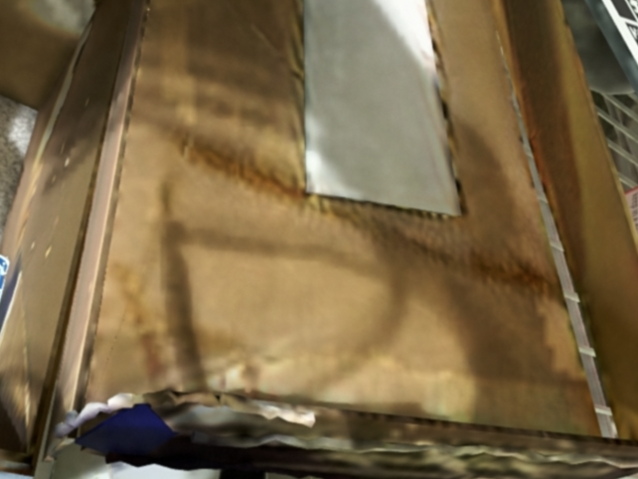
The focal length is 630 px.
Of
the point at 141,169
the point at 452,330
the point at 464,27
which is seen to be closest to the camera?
the point at 141,169

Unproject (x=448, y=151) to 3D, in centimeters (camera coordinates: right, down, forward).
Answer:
(4.8, -3.3, 24.1)

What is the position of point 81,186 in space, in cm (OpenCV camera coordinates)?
(-8.6, -1.9, 22.5)

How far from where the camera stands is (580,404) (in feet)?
0.685

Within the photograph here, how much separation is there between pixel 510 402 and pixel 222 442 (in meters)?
0.102

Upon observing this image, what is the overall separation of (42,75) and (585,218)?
348mm

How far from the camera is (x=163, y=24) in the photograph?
0.209 metres

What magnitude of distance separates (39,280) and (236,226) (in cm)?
9.9

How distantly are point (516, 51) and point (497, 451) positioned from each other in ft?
0.613

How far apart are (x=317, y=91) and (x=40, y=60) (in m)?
0.261

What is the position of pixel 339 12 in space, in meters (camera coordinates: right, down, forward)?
(0.008, -0.088, 0.252)

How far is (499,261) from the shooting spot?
0.225m

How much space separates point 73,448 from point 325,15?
30.6 cm

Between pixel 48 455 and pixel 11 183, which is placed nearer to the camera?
pixel 48 455

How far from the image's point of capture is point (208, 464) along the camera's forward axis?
143mm

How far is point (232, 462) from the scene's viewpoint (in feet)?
0.477

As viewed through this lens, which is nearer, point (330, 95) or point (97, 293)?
point (97, 293)

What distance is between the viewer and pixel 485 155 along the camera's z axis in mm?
252

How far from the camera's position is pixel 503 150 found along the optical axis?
0.259 metres

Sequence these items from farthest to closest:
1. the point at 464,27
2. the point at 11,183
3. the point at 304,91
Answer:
the point at 11,183 → the point at 464,27 → the point at 304,91

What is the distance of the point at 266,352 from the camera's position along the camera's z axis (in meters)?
0.167

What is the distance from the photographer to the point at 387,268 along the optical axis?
0.657 ft
